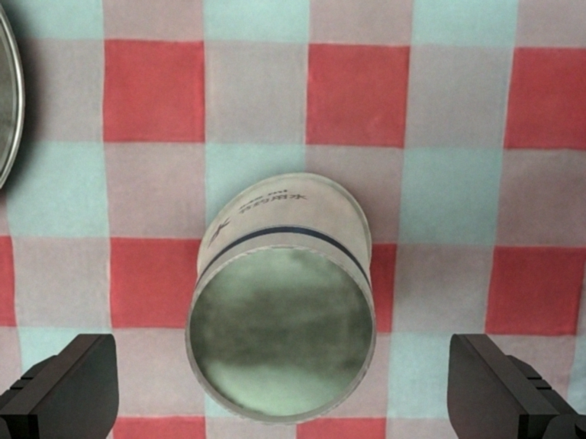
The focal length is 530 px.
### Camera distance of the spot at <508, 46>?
211 millimeters.

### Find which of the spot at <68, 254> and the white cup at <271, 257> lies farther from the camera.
The spot at <68, 254>.

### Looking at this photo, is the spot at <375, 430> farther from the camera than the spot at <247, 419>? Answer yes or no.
Yes.

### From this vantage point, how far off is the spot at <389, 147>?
219 millimeters.

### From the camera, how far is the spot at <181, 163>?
221 millimeters.

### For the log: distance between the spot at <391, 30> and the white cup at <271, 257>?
116 millimeters.

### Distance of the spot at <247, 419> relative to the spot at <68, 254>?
123 millimeters.

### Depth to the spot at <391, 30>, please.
210 millimeters.

